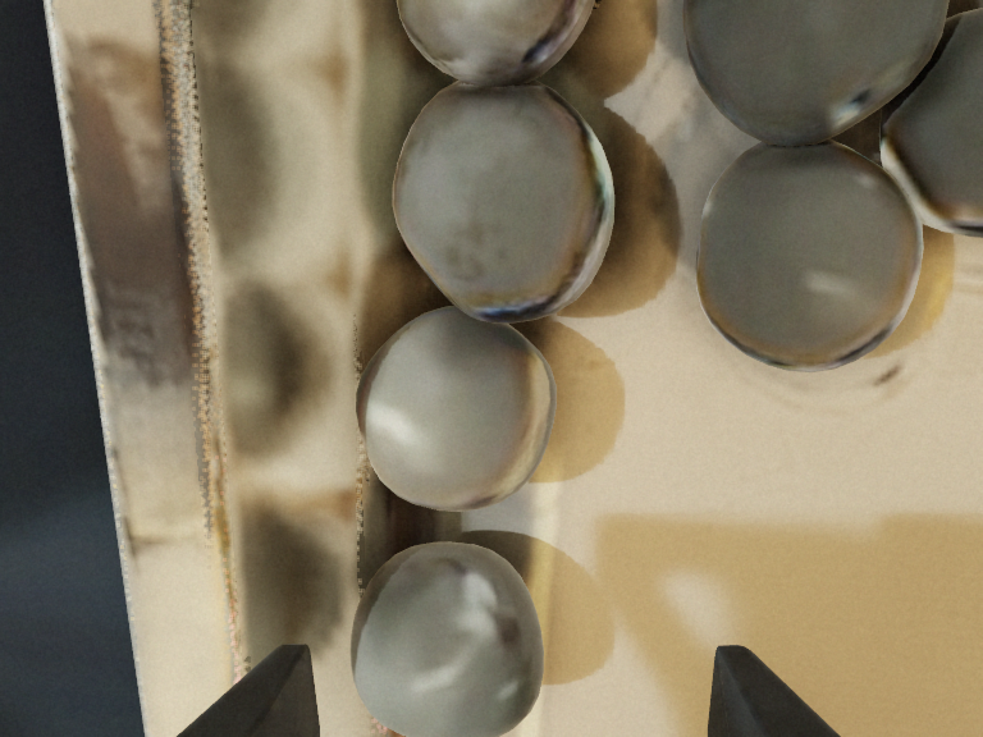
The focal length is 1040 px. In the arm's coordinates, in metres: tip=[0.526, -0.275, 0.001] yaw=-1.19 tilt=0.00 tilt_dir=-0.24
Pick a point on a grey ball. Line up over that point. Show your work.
Grey ball: pixel (446, 660)
Spot straight below the gripper: (514, 492)
Error right in the picture ≈ -0.009 m
Error up in the picture ≈ -0.023 m
Picture right, in the arm's axes = (cos(yaw), sin(yaw)) = (cos(-1.19), sin(-1.19)) = (0.372, -0.928)
Picture up, in the arm's axes = (-sin(yaw), cos(yaw)) = (0.928, 0.372)
Move = error right · picture right + error up · picture up = -0.009 · (0.372, -0.928) + (-0.023) · (0.928, 0.372) = (-0.025, 0.000) m
Target = tip + move = (0.526, -0.275) + (-0.025, 0.000) = (0.501, -0.275) m
Length of the move = √((-0.025)² + 0.000²) = 0.025 m
Lined up already (within 0.02 m)? 0.025 ≥ 0.02, so no
